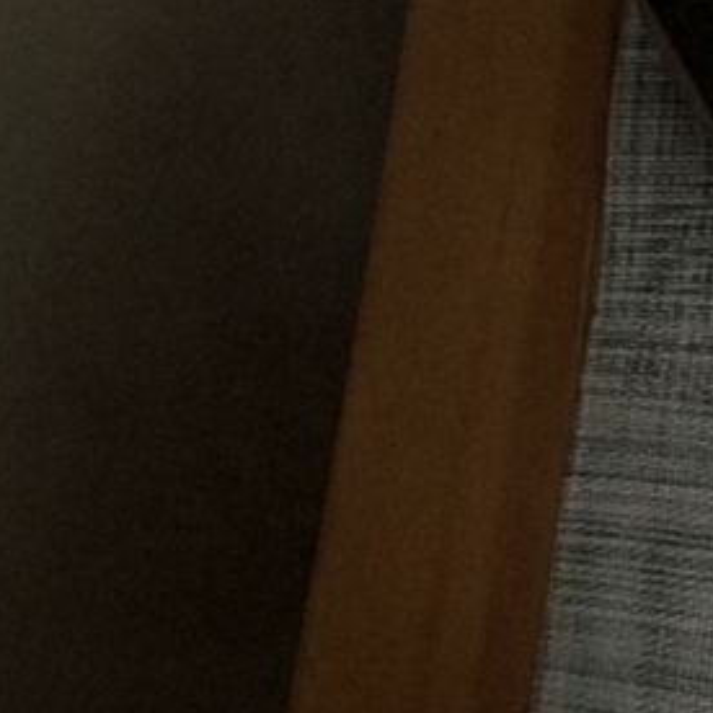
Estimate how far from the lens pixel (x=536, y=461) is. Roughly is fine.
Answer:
approx. 36 centimeters
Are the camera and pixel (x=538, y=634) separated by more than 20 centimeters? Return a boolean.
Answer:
true
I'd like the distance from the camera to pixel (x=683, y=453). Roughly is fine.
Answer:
approx. 34 centimeters
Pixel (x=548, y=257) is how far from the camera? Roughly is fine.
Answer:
approx. 37 centimeters
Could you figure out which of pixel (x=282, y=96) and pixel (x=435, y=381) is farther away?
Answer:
pixel (x=282, y=96)
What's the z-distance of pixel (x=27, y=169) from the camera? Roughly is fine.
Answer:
approx. 65 centimeters
